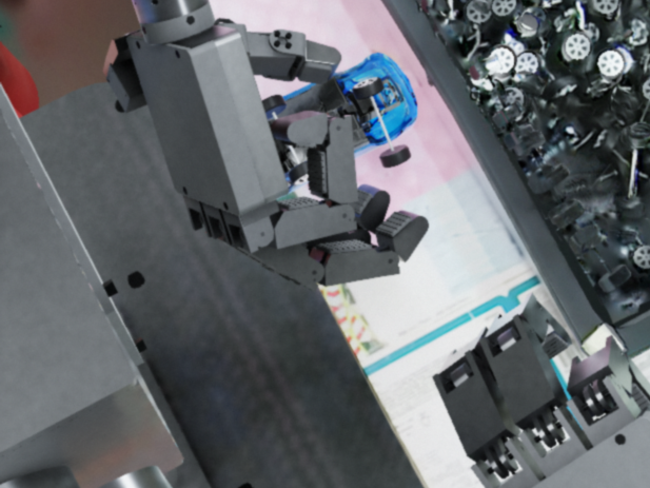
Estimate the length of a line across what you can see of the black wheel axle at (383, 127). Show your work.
Physical size ~ 5.8 cm
Edges: (364, 80), (398, 164)
Size in pixels = sqrt((398 - 364)**2 + (164 - 80)**2) = 91 px
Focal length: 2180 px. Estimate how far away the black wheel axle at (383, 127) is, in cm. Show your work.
Distance from the camera = focal length * physical size / size in pixels = 2180 * 5.8 / 91 = 138.9 cm
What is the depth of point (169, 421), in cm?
166.5
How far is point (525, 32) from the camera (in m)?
1.373
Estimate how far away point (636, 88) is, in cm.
138.3
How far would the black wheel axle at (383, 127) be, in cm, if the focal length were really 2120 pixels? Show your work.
Distance from the camera = focal length * physical size / size in pixels = 2120 * 5.8 / 91 = 135.1 cm
